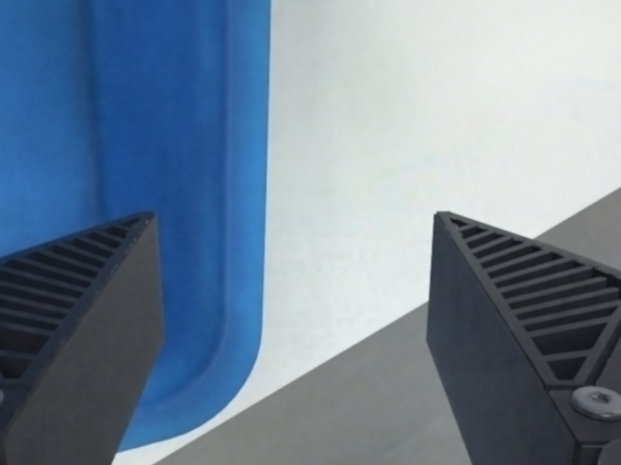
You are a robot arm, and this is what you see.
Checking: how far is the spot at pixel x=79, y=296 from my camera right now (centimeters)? About 9.7 centimeters.
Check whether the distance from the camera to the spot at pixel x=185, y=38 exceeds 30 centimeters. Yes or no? No.
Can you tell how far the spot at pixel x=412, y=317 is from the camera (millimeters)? 1306 millimeters.
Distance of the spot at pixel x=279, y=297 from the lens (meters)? Estimated at 0.279 meters.
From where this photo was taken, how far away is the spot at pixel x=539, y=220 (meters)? It's 0.327 meters away.
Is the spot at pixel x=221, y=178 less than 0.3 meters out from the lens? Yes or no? Yes.
